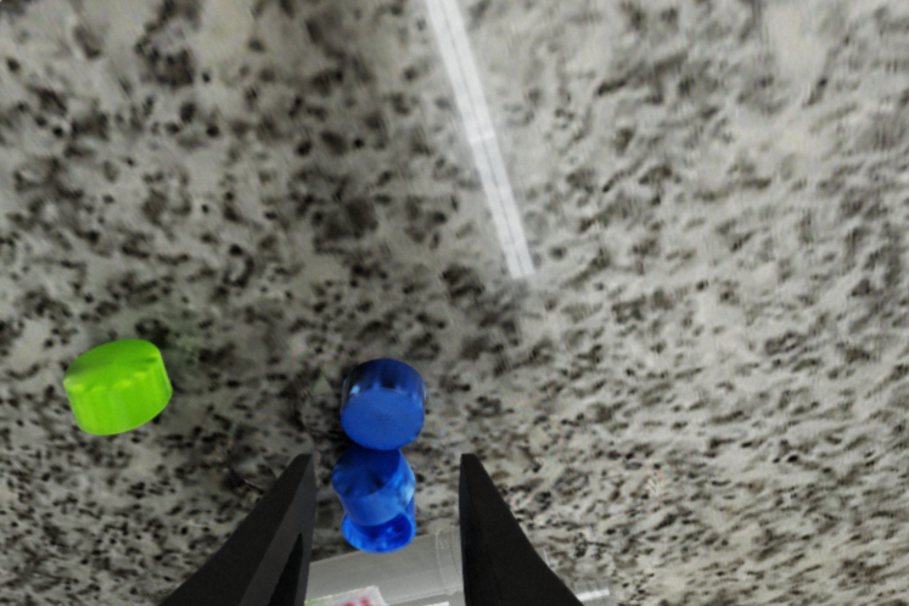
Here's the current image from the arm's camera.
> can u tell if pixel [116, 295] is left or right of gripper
left
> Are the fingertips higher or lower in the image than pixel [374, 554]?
higher
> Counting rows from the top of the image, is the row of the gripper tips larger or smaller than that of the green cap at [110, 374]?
larger
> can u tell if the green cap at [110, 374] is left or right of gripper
left
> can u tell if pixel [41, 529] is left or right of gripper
left
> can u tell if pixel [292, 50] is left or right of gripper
left
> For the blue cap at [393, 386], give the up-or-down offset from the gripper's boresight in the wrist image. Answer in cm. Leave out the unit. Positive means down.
-0.9
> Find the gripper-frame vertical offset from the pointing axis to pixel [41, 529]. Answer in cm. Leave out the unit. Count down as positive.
5.7
